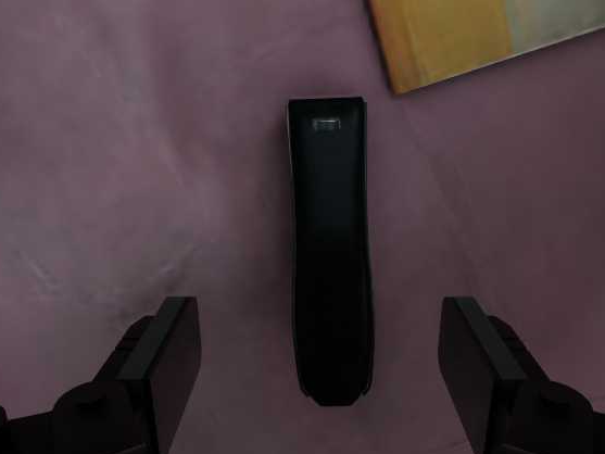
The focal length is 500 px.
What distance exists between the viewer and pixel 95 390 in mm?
88

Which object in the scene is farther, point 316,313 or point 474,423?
point 316,313

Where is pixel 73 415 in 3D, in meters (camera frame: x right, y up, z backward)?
(-0.038, -0.031, -0.084)

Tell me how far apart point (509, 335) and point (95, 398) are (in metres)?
0.089

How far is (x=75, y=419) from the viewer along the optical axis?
0.272 ft

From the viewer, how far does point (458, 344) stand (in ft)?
0.377

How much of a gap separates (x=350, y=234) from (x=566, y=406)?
10.5 centimetres

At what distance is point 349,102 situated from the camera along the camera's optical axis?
0.178 metres

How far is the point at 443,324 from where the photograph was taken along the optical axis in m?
0.128

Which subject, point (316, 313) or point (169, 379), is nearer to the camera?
point (169, 379)

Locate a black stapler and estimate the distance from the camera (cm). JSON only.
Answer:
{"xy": [327, 246], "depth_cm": 18.1}

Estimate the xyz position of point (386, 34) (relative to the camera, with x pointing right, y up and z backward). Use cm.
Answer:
(3.3, 7.6, -19.4)

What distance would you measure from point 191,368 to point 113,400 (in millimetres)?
39

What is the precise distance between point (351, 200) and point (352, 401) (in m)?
0.082

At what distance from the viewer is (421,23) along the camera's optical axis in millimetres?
193

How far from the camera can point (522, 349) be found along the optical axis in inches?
4.32

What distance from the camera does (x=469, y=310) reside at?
11.8 centimetres

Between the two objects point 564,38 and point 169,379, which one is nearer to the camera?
point 169,379
